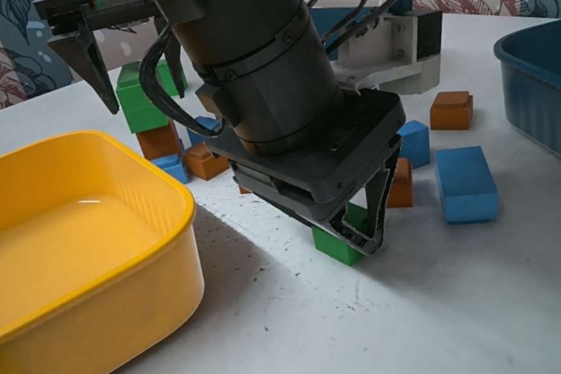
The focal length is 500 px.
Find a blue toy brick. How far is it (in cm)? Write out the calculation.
Pixel: (468, 202)
Endpoints: (438, 189), (494, 183)
Apparent size = √((494 − 438)² + (189 − 183)²) = 56 px
Physical size ≈ 3.7 cm
Distance from the camera = focal length × physical size / apparent size = 500 × 3.7 / 56 = 33.0 cm
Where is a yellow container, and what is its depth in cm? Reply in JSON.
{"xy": [89, 266], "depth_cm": 36.4}
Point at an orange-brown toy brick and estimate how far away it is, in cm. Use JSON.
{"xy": [455, 111], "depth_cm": 42.5}
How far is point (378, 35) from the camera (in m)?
0.280
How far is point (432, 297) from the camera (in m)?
0.276
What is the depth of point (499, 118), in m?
0.437
